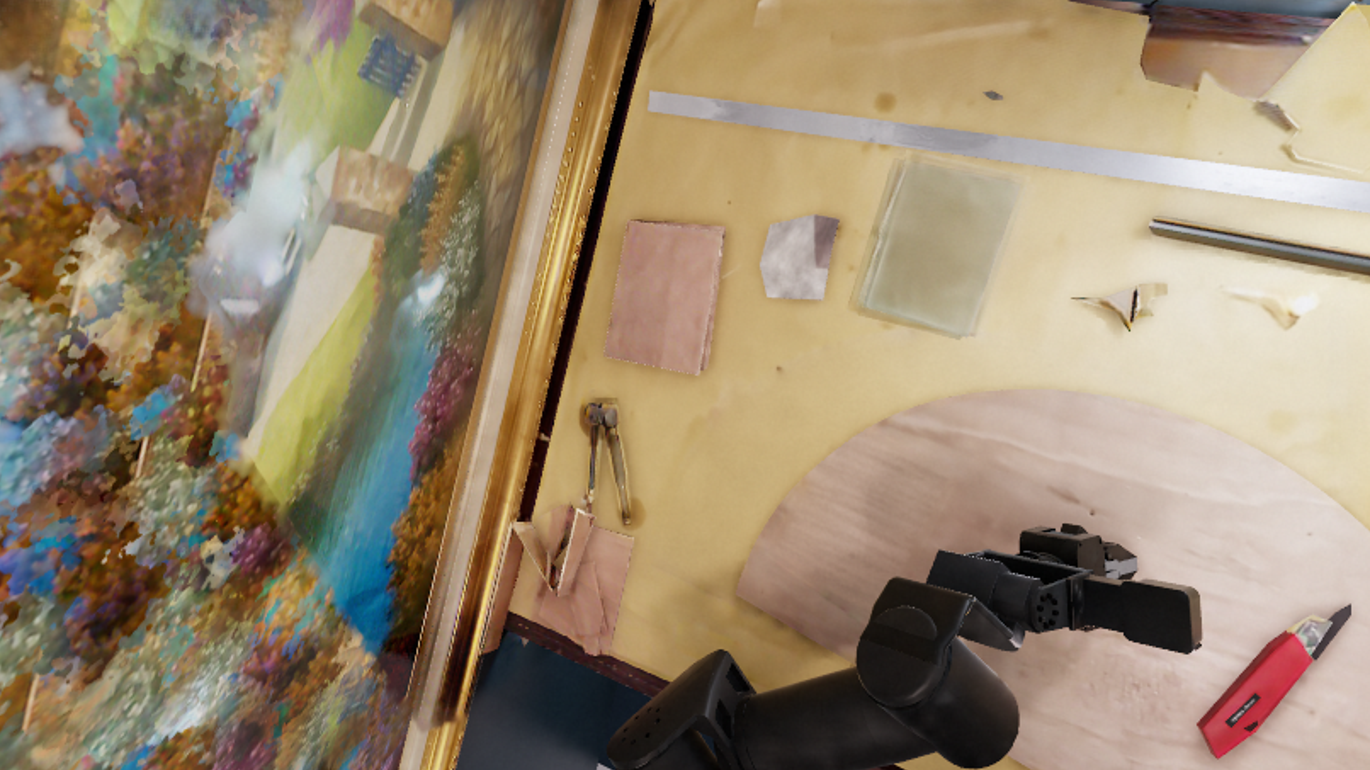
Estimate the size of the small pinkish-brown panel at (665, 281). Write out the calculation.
Real size ≈ 17.5 cm
Edge pixels: (651, 365), (675, 226)
Size in the image = √((675 - 651)² + (365 - 226)²) = 141 px
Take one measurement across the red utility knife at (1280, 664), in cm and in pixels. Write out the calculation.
Real size ≈ 15.7 cm
Edge pixels: (1208, 747), (1322, 618)
Size in the image = √((1322 - 1208)² + (747 - 618)²) = 172 px
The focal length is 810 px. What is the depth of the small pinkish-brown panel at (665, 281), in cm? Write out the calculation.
Distance from the camera = focal length · real size / size in the image = 810 · 17.5 / 141 = 100.5 cm
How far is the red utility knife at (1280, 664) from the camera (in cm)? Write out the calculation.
Distance from the camera = focal length · real size / size in the image = 810 · 15.7 / 172 = 73.9 cm
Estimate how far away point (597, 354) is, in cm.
104.4
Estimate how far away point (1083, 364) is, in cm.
83.3
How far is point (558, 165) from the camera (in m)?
1.00
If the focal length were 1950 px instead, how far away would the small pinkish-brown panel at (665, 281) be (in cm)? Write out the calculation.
Distance from the camera = focal length · real size / size in the image = 1950 · 17.5 / 141 = 242.0 cm
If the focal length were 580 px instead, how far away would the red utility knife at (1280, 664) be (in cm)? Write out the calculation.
Distance from the camera = focal length · real size / size in the image = 580 · 15.7 / 172 = 52.9 cm
